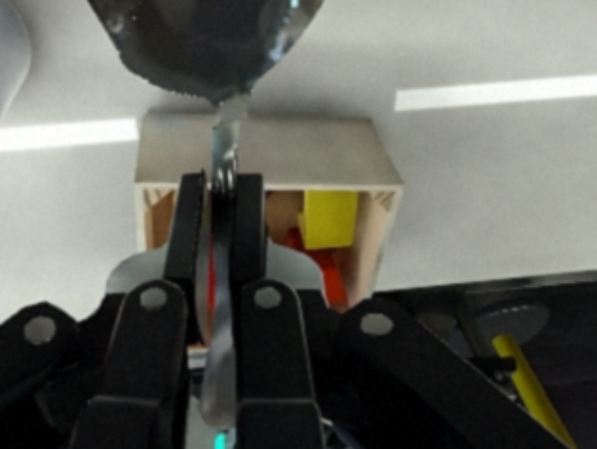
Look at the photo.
depth at the point at (350, 436): 11cm.
the point at (521, 97) distance to camera: 32cm.
nearest pick (the point at (156, 193), the point at (158, 368)): The point at (158, 368).
depth at the point at (276, 356): 9cm.
